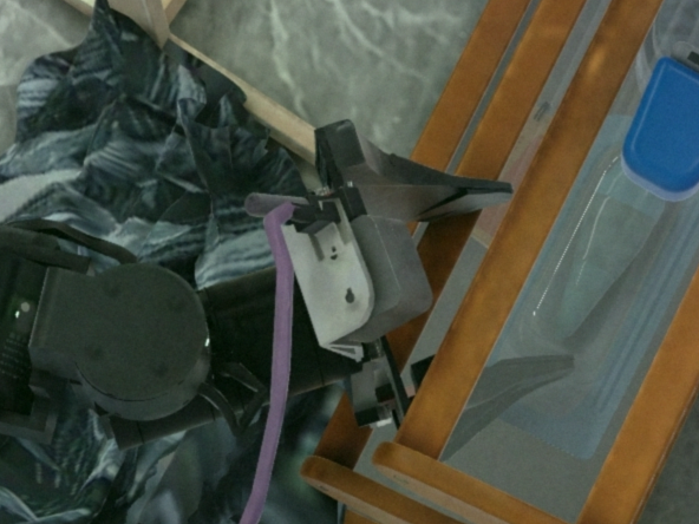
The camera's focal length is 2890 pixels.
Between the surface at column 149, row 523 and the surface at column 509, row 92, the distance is 0.26 metres.
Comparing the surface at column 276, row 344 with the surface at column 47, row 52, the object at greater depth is the surface at column 47, row 52.
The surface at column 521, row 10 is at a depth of 1.50 metres.
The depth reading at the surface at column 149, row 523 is 1.37 metres.
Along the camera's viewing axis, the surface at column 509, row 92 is 1.35 metres out.
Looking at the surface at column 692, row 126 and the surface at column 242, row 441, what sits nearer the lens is the surface at column 692, row 126.
